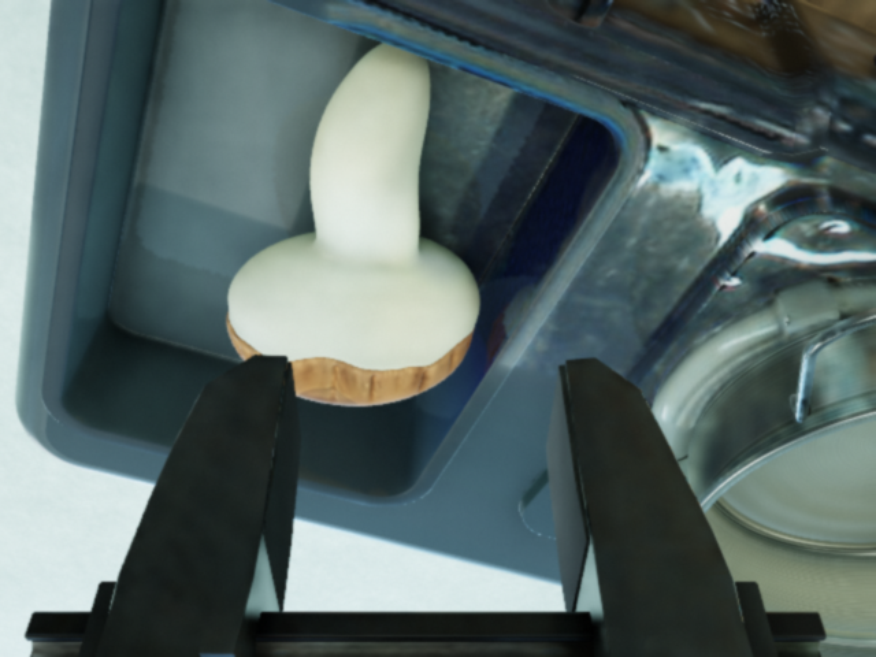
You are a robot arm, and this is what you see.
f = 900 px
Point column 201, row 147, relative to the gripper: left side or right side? left
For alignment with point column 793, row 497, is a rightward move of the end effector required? Yes
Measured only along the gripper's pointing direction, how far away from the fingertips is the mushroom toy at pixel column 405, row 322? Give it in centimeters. 4
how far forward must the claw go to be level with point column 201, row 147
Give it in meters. 0.08
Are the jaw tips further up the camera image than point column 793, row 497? Yes
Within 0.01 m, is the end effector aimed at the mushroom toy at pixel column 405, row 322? No
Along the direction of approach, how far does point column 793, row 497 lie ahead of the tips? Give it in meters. 0.03
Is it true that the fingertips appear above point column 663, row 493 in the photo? Yes
